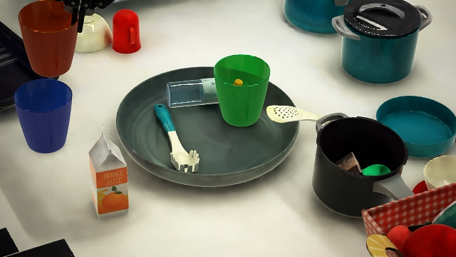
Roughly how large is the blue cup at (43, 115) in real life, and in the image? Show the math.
Physical span ≈ 10.2 cm
Edge pixels: (43, 78), (43, 153)
Span in the image = 153 - 78 = 75 px
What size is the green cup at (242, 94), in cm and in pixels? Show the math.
Physical span ≈ 10.1 cm
Edge pixels: (242, 54), (242, 126)
Span in the image = 126 - 54 = 72 px
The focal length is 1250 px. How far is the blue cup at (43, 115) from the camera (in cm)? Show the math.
Depth = focal length · physical span / span in the image = 1250 · 10.2 / 75 = 170.0 cm
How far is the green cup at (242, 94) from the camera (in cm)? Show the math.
Depth = focal length · physical span / span in the image = 1250 · 10.1 / 72 = 175.3 cm
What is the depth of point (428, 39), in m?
1.95
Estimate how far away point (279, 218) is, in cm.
159.8
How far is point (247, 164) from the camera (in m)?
1.68
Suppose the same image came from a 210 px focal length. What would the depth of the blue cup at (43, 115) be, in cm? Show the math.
Depth = focal length · physical span / span in the image = 210 · 10.2 / 75 = 28.6 cm
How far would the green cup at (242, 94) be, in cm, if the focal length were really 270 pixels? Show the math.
Depth = focal length · physical span / span in the image = 270 · 10.1 / 72 = 37.9 cm
